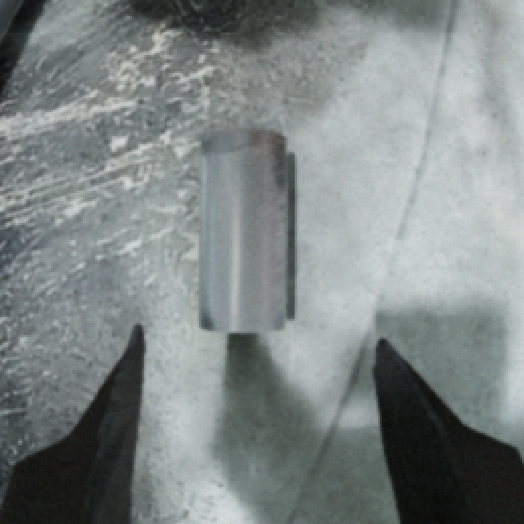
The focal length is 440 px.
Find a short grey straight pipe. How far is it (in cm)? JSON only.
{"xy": [237, 280], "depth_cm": 11.2}
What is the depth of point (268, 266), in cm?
11.3
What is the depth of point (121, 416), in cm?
6.4
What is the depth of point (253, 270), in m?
0.112
